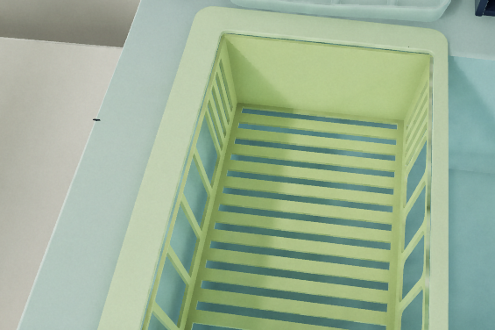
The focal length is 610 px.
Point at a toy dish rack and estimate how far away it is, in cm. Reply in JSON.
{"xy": [354, 87], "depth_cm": 32.6}
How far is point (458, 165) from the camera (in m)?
0.379
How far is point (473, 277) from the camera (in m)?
0.343
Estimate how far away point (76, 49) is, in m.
0.426
